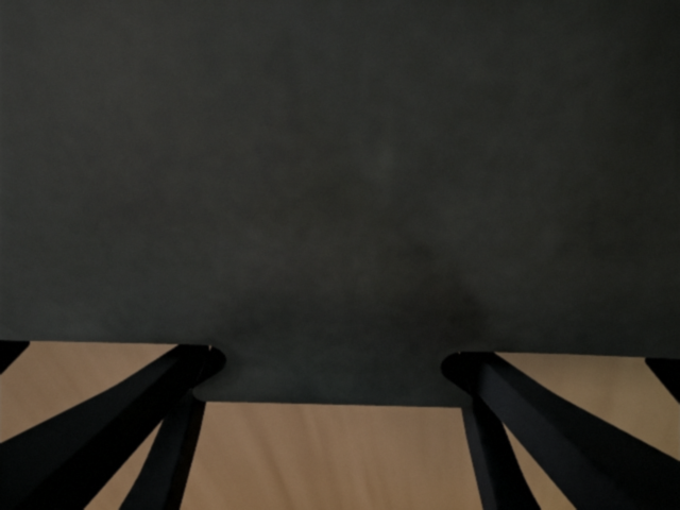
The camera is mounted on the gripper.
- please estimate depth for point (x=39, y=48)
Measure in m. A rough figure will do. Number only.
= 0.06
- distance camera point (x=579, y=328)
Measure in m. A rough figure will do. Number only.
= 0.09
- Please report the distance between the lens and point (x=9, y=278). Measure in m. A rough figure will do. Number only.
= 0.08
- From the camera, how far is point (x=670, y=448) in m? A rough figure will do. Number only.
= 0.19
